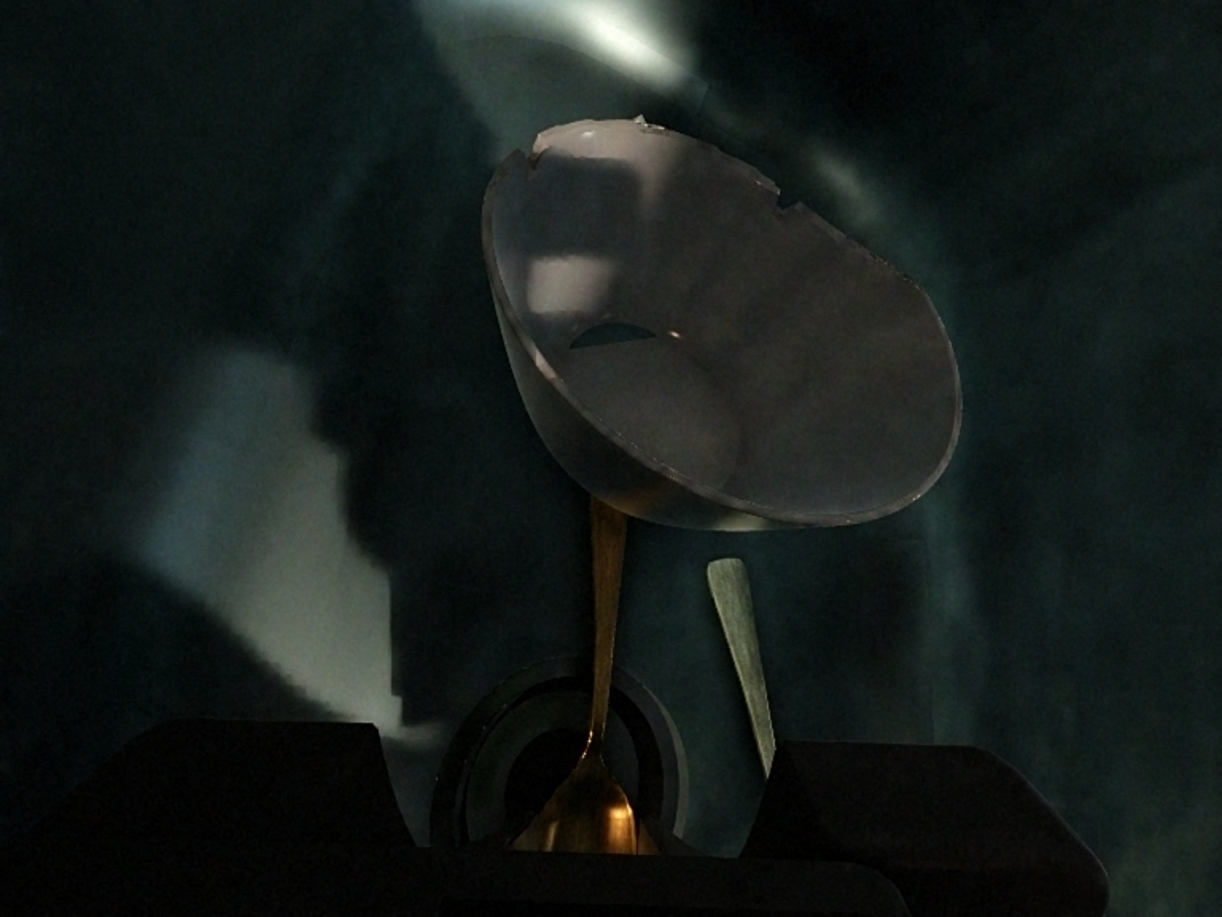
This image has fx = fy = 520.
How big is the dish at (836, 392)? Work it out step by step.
Real size ≈ 14.3 cm
Edges: (483, 198), (914, 500)
Size in pixels = √((914 − 483)² + (500 − 198)²) = 526 px
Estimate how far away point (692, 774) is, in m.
0.20
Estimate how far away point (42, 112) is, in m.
0.08
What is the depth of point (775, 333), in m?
0.23
